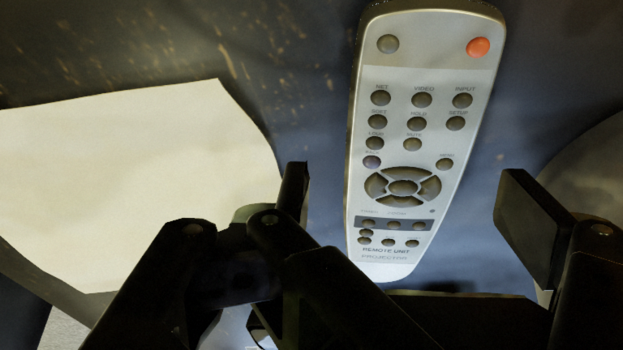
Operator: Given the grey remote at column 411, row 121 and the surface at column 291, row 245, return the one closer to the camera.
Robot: surface at column 291, row 245
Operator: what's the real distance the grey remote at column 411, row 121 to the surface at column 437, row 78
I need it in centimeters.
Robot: 1.9
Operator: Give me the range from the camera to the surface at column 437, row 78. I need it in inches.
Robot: 6.3
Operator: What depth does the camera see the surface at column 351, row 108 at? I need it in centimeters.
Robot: 17.2
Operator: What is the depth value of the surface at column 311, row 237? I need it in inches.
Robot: 4.5
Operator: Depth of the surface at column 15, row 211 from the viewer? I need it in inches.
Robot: 9.8
